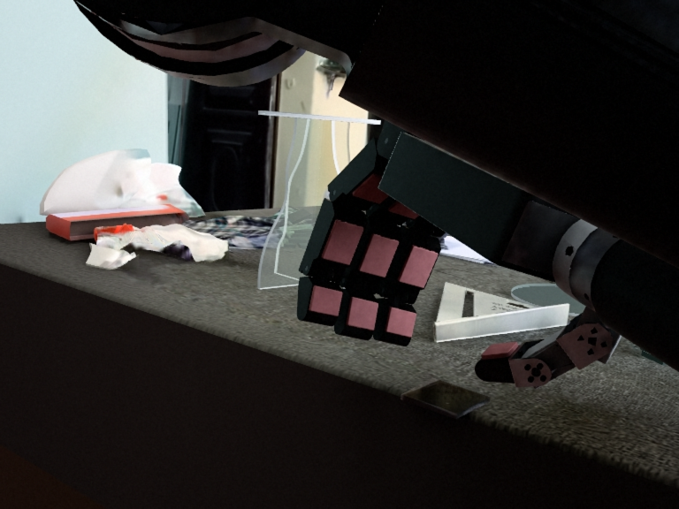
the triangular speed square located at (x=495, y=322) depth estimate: 768 mm
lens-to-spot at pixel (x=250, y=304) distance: 809 mm
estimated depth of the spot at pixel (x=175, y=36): 211 mm
